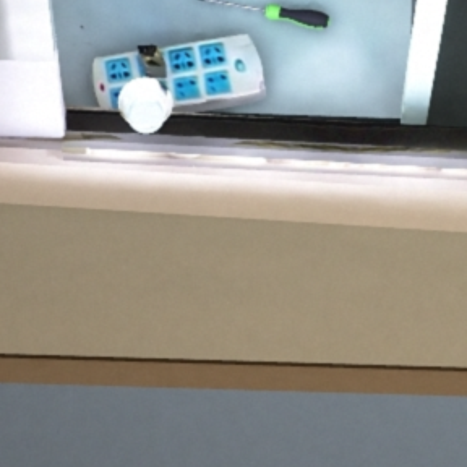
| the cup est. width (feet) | 0.2 |
